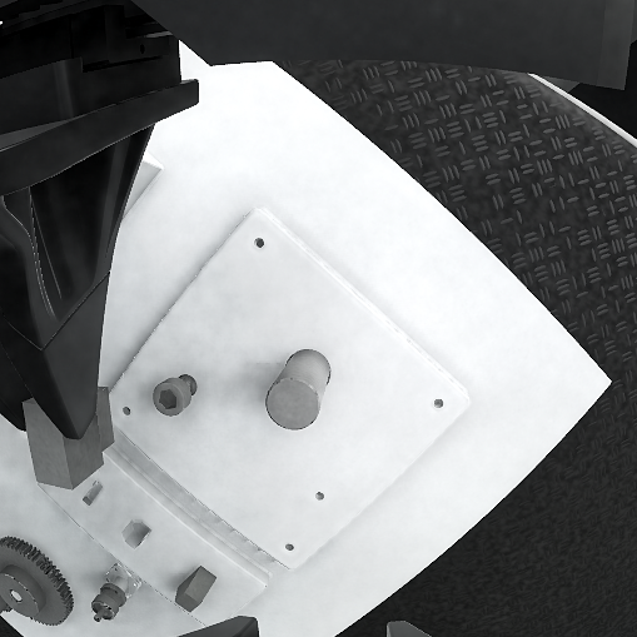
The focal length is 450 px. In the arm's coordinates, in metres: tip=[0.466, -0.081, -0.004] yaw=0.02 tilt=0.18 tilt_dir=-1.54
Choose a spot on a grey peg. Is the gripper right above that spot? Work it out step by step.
Grey peg: pixel (295, 391)
Spot straight below the gripper: (339, 460)
Gap right in the image ~ -0.010 m
Gap up in the image ~ 0.041 m
Image right, in the arm's axes = (cos(yaw), sin(yaw)) = (cos(0.02), sin(0.02)) = (1.000, 0.020)
Image up, in the arm's axes = (-sin(yaw), cos(yaw)) = (-0.020, 1.000)
Move = gap right * image right + gap up * image up = -0.010 * (1.000, 0.020) + 0.041 * (-0.020, 1.000) = (-0.011, 0.041) m
Target = tip + move = (0.466, -0.081) + (-0.011, 0.041) = (0.455, -0.040) m
Distance to move = sqrt((-0.011)**2 + 0.041**2) = 0.042 m
Lined up (within 0.02 m)? 0.042 >= 0.02, so no
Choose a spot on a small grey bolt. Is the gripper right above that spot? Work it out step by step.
Small grey bolt: pixel (178, 397)
Spot straight below the gripper: (339, 460)
Gap right in the image ~ -0.056 m
Gap up in the image ~ 0.031 m
Image right, in the arm's axes = (cos(yaw), sin(yaw)) = (cos(0.02), sin(0.02)) = (1.000, 0.020)
Image up, in the arm's axes = (-sin(yaw), cos(yaw)) = (-0.020, 1.000)
Move = gap right * image right + gap up * image up = -0.056 * (1.000, 0.020) + 0.031 * (-0.020, 1.000) = (-0.057, 0.030) m
Target = tip + move = (0.466, -0.081) + (-0.057, 0.030) = (0.409, -0.051) m
Distance to move = sqrt((-0.057)**2 + 0.030**2) = 0.064 m
Lined up (within 0.02 m)? 0.064 >= 0.02, so no
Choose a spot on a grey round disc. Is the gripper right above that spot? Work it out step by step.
Grey round disc: pixel (35, 587)
Spot straight below the gripper: (339, 460)
Gap right in the image ~ -0.177 m
Gap up in the image ~ -0.096 m
Image right, in the arm's axes = (cos(yaw), sin(yaw)) = (cos(0.02), sin(0.02)) = (1.000, 0.020)
Image up, in the arm's axes = (-sin(yaw), cos(yaw)) = (-0.020, 1.000)
Move = gap right * image right + gap up * image up = -0.177 * (1.000, 0.020) + (-0.096) * (-0.020, 1.000) = (-0.175, -0.100) m
Target = tip + move = (0.466, -0.081) + (-0.175, -0.100) = (0.291, -0.181) m
Distance to move = sqrt((-0.175)**2 + (-0.100)**2) = 0.202 m
Lined up (within 0.02 m)? 0.202 >= 0.02, so no
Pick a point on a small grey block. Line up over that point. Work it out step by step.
Small grey block: pixel (200, 577)
Spot straight below the gripper: (339, 460)
Gap right in the image ~ -0.064 m
Gap up in the image ~ -0.061 m
Image right, in the arm's axes = (cos(yaw), sin(yaw)) = (cos(0.02), sin(0.02)) = (1.000, 0.020)
Image up, in the arm's axes = (-sin(yaw), cos(yaw)) = (-0.020, 1.000)
Move = gap right * image right + gap up * image up = -0.064 * (1.000, 0.020) + (-0.061) * (-0.020, 1.000) = (-0.063, -0.062) m
Target = tip + move = (0.466, -0.081) + (-0.063, -0.062) = (0.403, -0.143) m
Distance to move = sqrt((-0.063)**2 + (-0.062)**2) = 0.088 m
Lined up already (within 0.02 m)? 0.088 >= 0.02, so no
